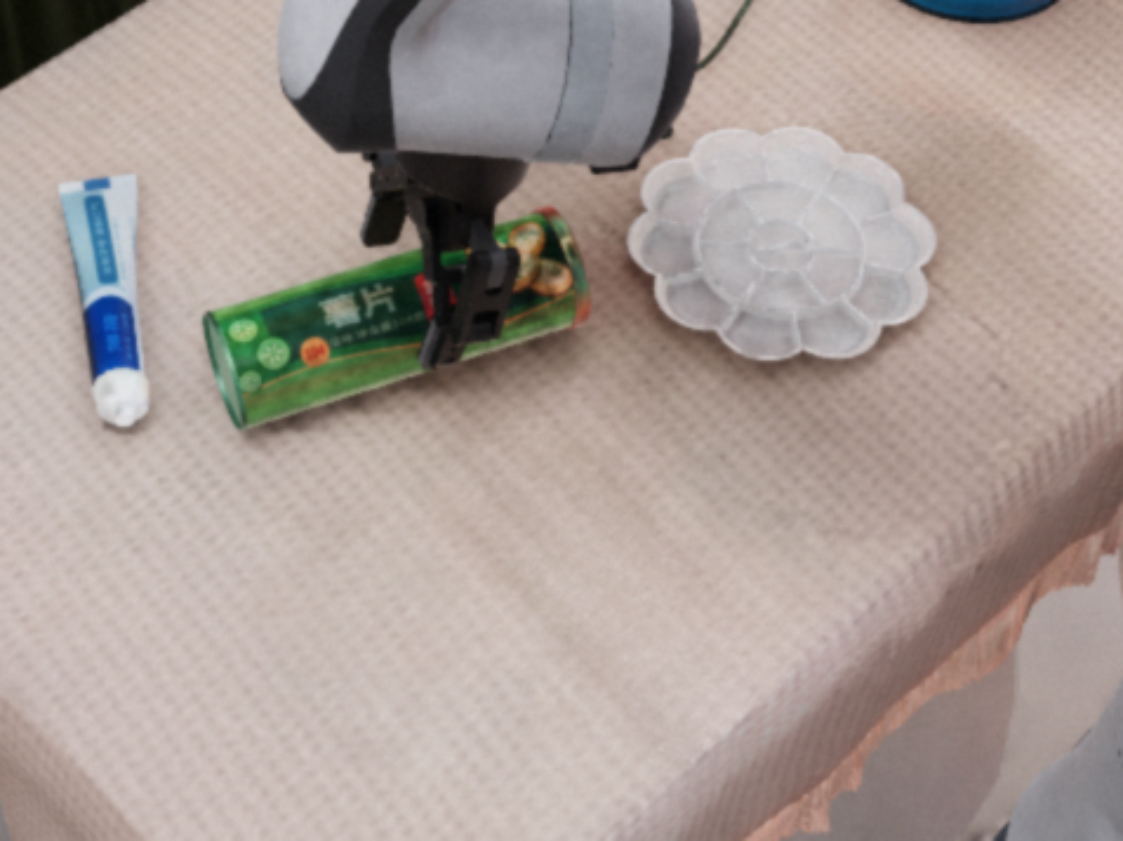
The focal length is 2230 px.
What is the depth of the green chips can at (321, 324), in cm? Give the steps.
Actual size ≈ 6.7 cm
Edges: (308, 280), (343, 397)
Apparent size = √((343 − 308)² + (397 − 280)²) = 122 px
Depth = focal length × actual size ÷ apparent size = 2230 × 6.7 ÷ 122 = 122.5 cm
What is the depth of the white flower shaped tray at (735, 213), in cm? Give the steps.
Actual size ≈ 17.9 cm
Edges: (628, 243), (937, 243)
Apparent size = 937 − 628 = 309 px
Depth = focal length × actual size ÷ apparent size = 2230 × 17.9 ÷ 309 = 129.2 cm
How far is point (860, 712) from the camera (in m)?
1.23
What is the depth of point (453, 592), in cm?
117.5
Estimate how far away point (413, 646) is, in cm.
115.5
